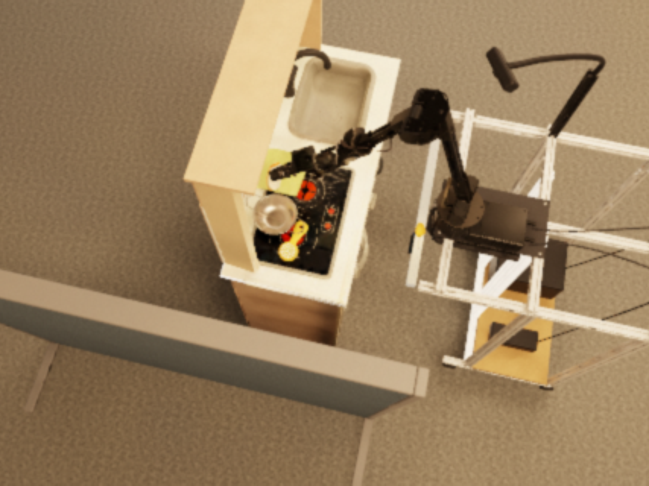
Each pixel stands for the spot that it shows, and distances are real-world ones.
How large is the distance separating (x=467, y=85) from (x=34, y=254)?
1.67 meters

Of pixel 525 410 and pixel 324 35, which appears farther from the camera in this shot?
pixel 324 35

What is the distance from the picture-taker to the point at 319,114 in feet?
5.20

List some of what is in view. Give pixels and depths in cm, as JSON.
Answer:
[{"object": "yellow brush", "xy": [288, 251], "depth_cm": 134.7}, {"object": "metal container", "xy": [277, 213], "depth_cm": 140.4}]

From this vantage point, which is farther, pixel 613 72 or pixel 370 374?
pixel 613 72

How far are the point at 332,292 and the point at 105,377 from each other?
3.187 feet

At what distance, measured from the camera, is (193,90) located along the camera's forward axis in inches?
91.84

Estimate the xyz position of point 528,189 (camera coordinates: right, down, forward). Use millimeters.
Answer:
(714, -189, 2205)

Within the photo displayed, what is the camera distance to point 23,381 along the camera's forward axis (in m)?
1.93

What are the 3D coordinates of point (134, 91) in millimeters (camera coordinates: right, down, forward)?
(-714, -568, 2326)

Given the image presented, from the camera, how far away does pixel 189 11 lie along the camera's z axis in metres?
2.47

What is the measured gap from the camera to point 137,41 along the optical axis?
94.90 inches

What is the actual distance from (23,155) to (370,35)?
1371mm

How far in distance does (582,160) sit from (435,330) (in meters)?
0.84

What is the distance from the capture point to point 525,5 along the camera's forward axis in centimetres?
250.4

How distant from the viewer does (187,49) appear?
240.1cm

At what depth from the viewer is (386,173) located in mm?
2217

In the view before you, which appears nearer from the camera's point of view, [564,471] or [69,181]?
[564,471]
